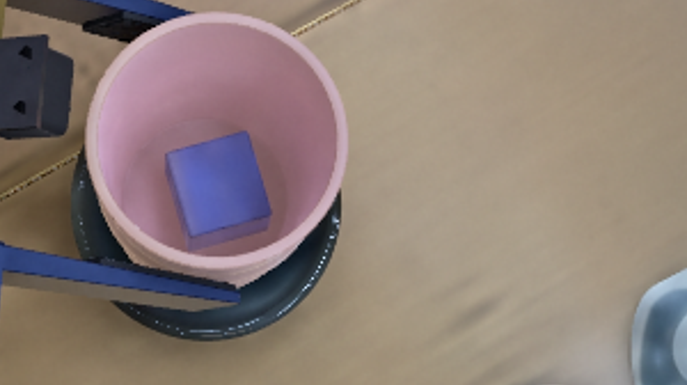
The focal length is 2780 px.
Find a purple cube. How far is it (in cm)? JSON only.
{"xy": [211, 173], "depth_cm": 90.8}
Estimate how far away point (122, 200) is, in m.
0.934
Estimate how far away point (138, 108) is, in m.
0.897
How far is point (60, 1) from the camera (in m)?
0.852
